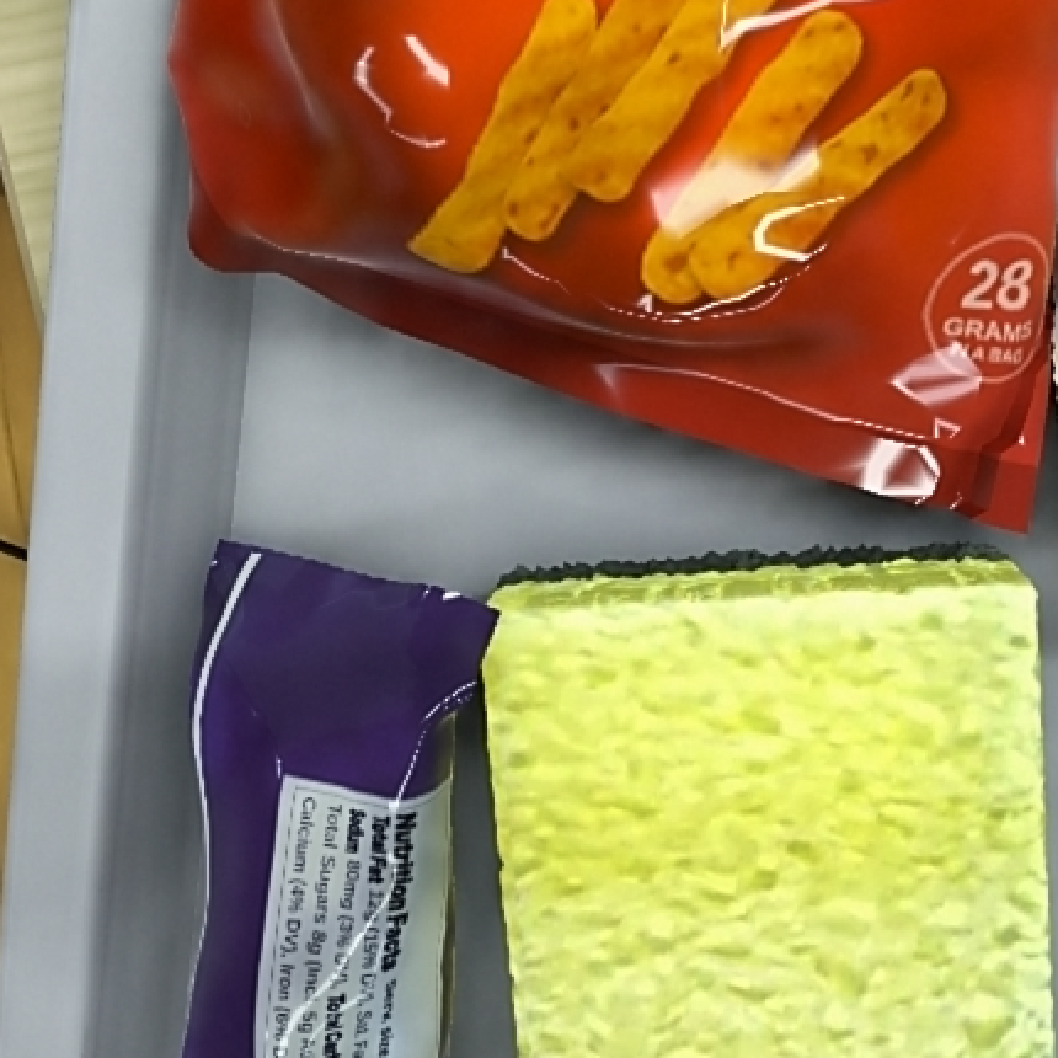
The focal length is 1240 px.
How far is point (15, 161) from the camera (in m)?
0.176
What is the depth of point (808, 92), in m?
0.125
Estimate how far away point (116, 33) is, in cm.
15.2
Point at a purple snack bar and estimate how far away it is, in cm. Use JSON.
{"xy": [345, 1024], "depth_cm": 15.1}
